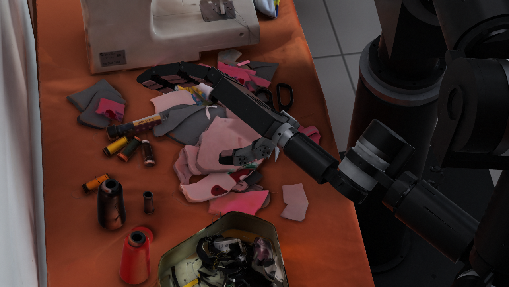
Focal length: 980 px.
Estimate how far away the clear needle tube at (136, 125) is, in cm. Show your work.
Real size ≈ 10.6 cm
Edge pixels: (116, 132), (166, 117)
Apparent size = √((166 − 116)² + (132 − 117)²) = 52 px
Depth = focal length × real size / apparent size = 980 × 10.6 / 52 = 199.8 cm
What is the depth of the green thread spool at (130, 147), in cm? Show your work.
Real size ≈ 5.9 cm
Edge pixels: (120, 159), (139, 138)
Apparent size = √((139 − 120)² + (159 − 138)²) = 28 px
Depth = focal length × real size / apparent size = 980 × 5.9 / 28 = 206.5 cm
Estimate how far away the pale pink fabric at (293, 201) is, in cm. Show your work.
Real size ≈ 4.9 cm
Edge pixels: (283, 201), (308, 203)
Apparent size = √((308 − 283)² + (203 − 201)²) = 25 px
Depth = focal length × real size / apparent size = 980 × 4.9 / 25 = 192.1 cm
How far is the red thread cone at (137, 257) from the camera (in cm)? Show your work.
Real size ≈ 5.1 cm
Edge pixels: (121, 257), (149, 257)
Apparent size = 149 − 121 = 28 px
Depth = focal length × real size / apparent size = 980 × 5.1 / 28 = 178.5 cm
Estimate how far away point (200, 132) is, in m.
2.006
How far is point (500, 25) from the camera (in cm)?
131.0
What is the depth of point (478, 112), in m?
1.208
